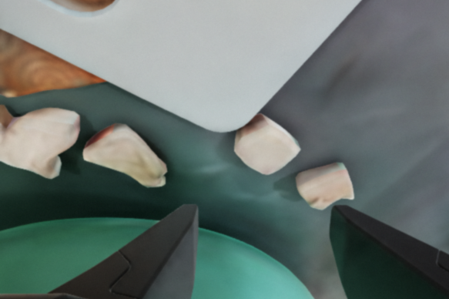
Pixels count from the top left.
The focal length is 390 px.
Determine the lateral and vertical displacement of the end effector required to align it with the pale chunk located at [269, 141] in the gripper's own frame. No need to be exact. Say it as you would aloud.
right one centimetre / up one centimetre

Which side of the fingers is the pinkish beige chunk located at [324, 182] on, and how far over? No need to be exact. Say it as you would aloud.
right three centimetres

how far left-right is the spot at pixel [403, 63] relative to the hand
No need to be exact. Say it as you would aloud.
right six centimetres

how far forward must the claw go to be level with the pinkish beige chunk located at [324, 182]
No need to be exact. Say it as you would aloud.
six centimetres

